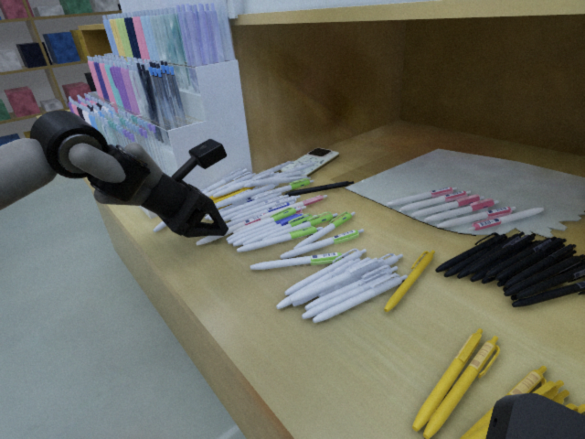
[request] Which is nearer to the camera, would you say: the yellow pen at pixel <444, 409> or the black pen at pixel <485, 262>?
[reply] The yellow pen at pixel <444, 409> and the black pen at pixel <485, 262> differ in depth, and the closer of them is the yellow pen.
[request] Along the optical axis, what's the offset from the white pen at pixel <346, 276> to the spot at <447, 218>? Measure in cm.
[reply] From the camera, the spot at <447, 218> is more distant than the white pen at pixel <346, 276> by 13.1 centimetres.
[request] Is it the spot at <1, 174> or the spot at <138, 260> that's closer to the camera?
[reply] The nearer to the camera, of the spot at <1, 174> and the spot at <138, 260>, is the spot at <1, 174>.
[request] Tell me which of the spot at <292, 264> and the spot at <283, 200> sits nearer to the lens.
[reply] For the spot at <292, 264> versus the spot at <283, 200>, closer to the camera is the spot at <292, 264>.
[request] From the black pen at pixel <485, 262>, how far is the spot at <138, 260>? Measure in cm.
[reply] The black pen at pixel <485, 262> and the spot at <138, 260> sit about 127.1 centimetres from each other.
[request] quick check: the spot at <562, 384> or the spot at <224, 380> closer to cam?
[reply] Of the spot at <562, 384> and the spot at <224, 380>, the camera is closer to the spot at <562, 384>.
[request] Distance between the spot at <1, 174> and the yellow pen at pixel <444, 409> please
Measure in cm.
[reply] Taking depth into account, the spot at <1, 174> and the yellow pen at pixel <444, 409> are 47.7 centimetres apart.
